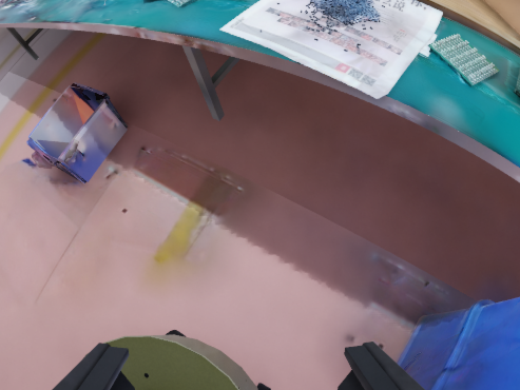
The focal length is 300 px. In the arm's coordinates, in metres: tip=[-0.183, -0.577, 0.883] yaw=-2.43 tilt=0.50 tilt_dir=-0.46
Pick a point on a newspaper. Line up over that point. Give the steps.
Newspaper: pixel (374, 79)
Going straight down, the gripper lands at: (288, 327)
Offset right in the picture ≈ 0.148 m
Offset up in the picture ≈ 0.285 m
Picture right, in the arm's axes = (cos(yaw), sin(yaw)) = (cos(-2.43), sin(-2.43)) = (-0.757, -0.653)
Picture up, in the arm's axes = (-sin(yaw), cos(yaw)) = (0.653, -0.757)
Move = offset right × picture right + offset up × picture up = 0.148 × (-0.757, -0.653) + 0.285 × (0.653, -0.757) = (0.074, -0.312) m
New position = tip + move = (-0.183, -0.577) + (0.074, -0.312) = (-0.109, -0.889) m
Distance to move = √(0.074² + (-0.312)²) = 0.321 m
Lined up already (within 0.02 m)? 0.321 ≥ 0.02, so no
